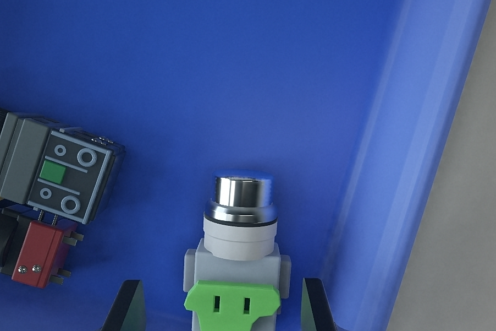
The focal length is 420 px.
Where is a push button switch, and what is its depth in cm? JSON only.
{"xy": [53, 175], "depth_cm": 15.9}
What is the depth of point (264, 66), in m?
0.182
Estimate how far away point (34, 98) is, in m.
0.185
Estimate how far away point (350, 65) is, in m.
0.182
